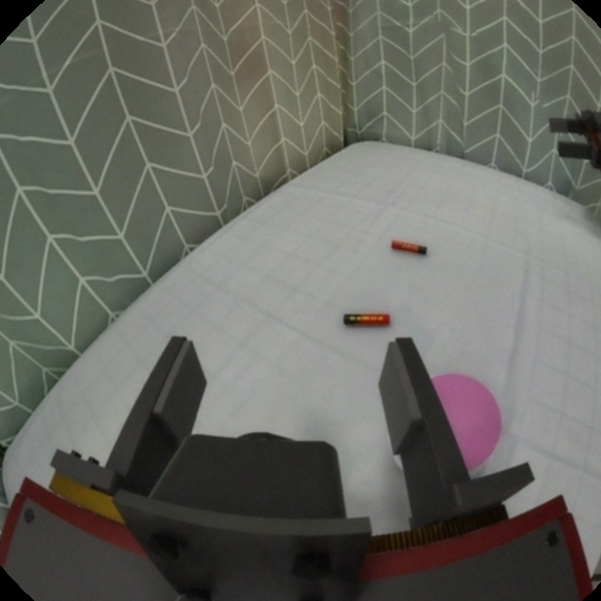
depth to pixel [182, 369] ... 9.5 centimetres
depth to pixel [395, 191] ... 41.7 centimetres
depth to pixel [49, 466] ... 18.6 centimetres
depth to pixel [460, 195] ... 39.0 centimetres
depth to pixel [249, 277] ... 32.8 centimetres
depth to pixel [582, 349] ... 18.1 centimetres
